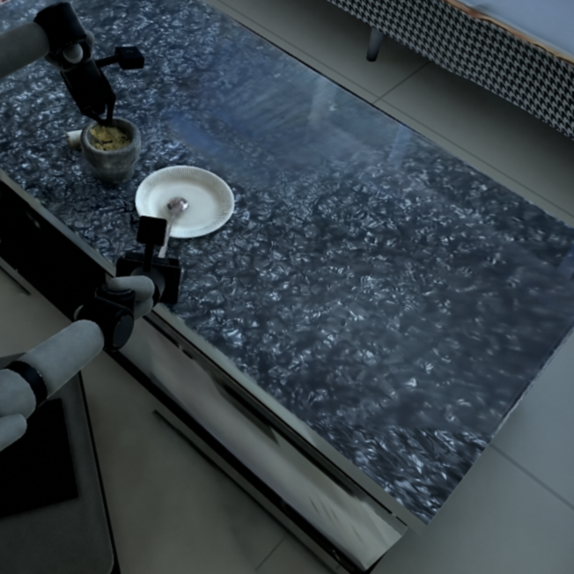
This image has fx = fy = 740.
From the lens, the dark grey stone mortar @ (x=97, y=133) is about 1.36 m away.
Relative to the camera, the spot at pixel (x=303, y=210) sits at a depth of 1.41 m.
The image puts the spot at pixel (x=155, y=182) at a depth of 1.39 m.
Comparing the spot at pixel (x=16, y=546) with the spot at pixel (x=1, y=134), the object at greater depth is the spot at pixel (x=1, y=134).
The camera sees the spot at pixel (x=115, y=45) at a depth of 1.65 m.
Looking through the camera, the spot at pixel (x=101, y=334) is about 0.98 m away.
